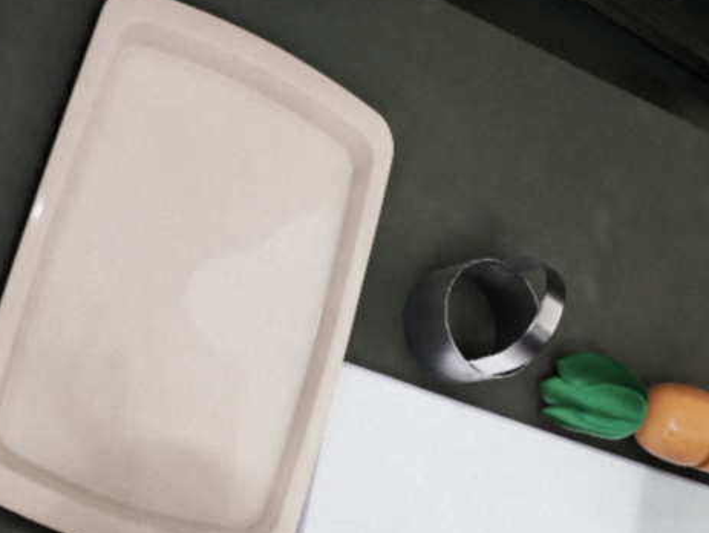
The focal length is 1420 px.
The z-distance from the camera to the orange carrot near (691, 411) is twenty-seven inches.
The camera is separated from the steel biscuit cutter near (516, 310) by twenty-six inches.
A straight line from the orange carrot near (691, 411) to the tray near (182, 215) would be eleven inches long.
The depth of point (107, 317) is twenty-three inches.
The estimated depth of point (421, 244) from the camera is twenty-six inches.
The distance from the camera to the tray near (182, 215) is twenty-four inches.
